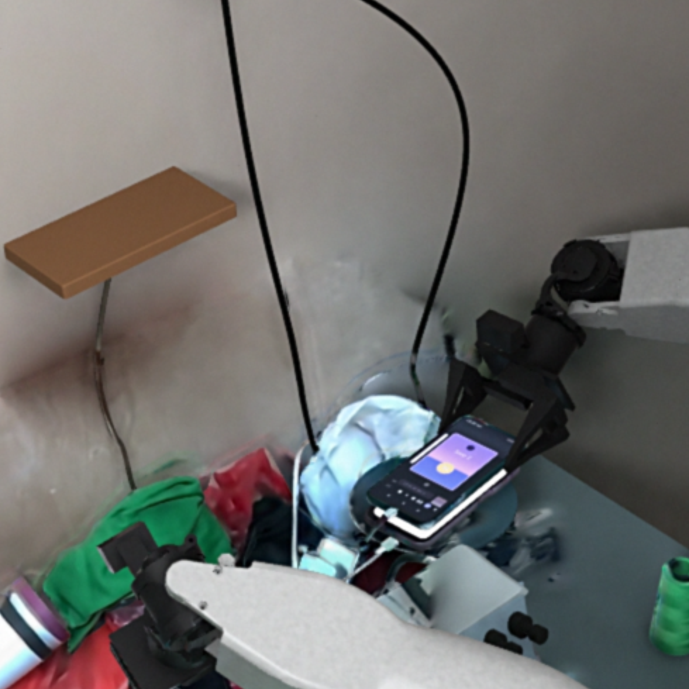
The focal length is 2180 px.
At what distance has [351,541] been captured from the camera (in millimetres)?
2241

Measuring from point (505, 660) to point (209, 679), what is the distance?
19.56 inches

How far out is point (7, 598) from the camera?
2050 millimetres

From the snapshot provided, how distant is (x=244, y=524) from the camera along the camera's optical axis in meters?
2.158

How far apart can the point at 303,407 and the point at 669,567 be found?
39.1 centimetres

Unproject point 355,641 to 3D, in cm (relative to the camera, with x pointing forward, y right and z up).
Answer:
(162.6, 0.8, -22.1)

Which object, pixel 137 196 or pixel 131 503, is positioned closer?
pixel 137 196

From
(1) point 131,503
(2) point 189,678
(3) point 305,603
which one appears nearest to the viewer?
(3) point 305,603

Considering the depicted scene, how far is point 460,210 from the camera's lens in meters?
2.205

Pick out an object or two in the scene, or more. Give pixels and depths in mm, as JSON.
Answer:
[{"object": "green thread cone", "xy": [681, 593], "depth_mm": 2110}, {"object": "black phone", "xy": [465, 444], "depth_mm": 2182}]

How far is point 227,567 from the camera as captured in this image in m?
1.638

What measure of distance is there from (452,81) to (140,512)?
1.718 feet

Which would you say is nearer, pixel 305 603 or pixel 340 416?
pixel 305 603

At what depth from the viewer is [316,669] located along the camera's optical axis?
1614mm

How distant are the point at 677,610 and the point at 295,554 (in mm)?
376

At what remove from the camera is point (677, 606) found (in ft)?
6.958

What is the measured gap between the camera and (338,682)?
1.614 m

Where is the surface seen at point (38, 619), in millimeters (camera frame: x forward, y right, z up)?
(2040, -285, -256)
